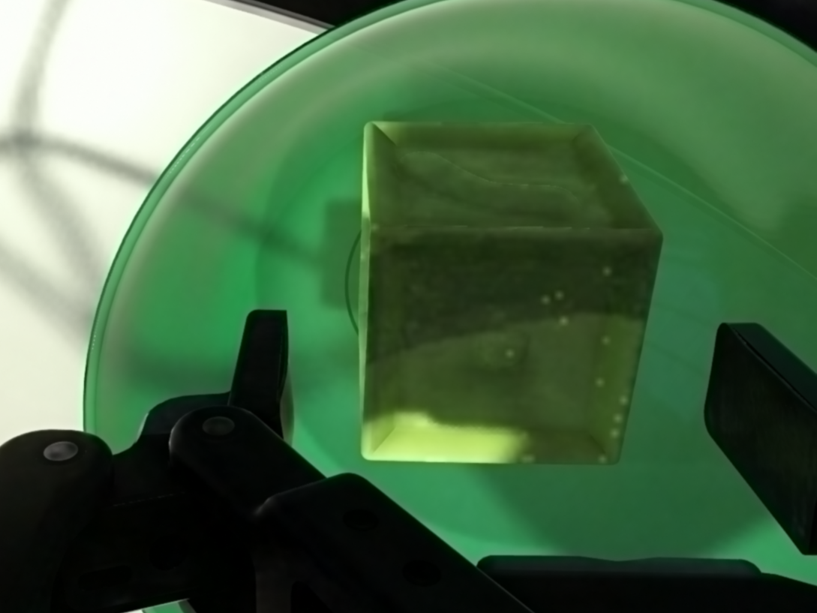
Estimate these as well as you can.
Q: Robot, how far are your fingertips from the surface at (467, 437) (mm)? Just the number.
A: 26
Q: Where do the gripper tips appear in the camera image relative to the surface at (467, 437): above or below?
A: above
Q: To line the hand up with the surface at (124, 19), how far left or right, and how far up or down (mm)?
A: left 79 / up 53
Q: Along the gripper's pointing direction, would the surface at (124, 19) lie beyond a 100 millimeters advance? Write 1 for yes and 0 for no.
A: 0
